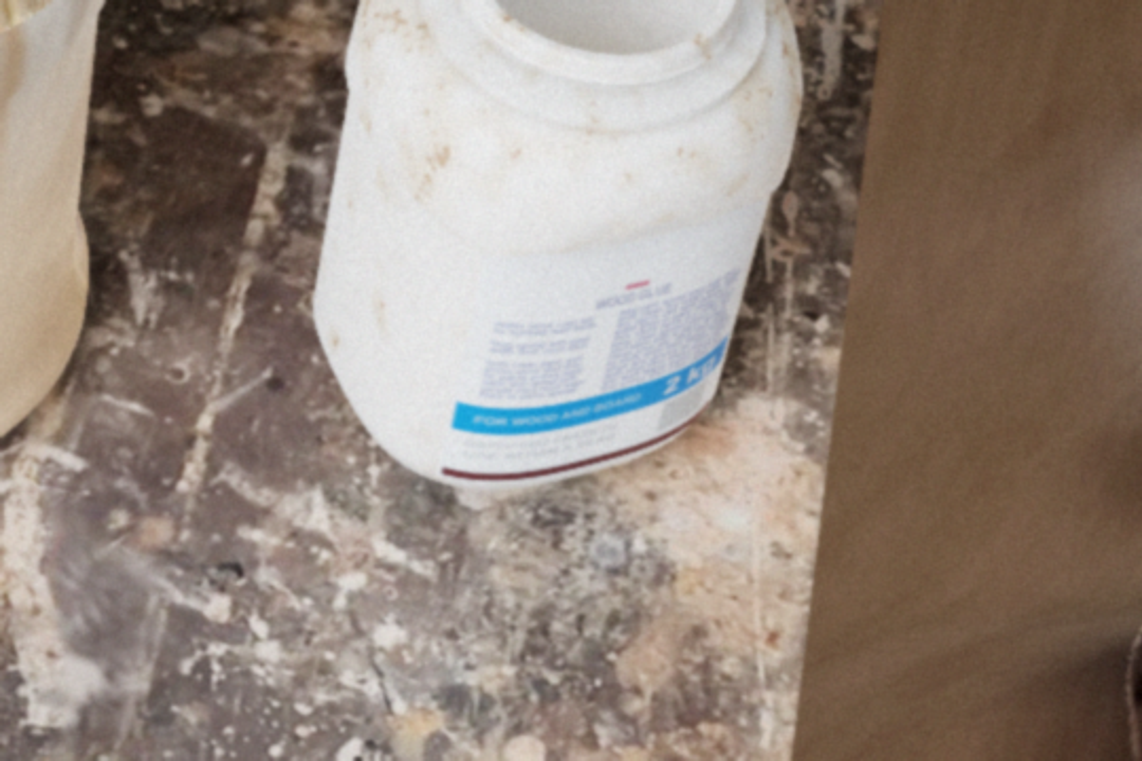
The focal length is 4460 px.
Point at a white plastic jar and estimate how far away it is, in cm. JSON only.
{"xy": [523, 140], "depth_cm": 127.1}
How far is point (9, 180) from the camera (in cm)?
127.3
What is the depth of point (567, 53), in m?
1.268
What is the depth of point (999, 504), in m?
2.137
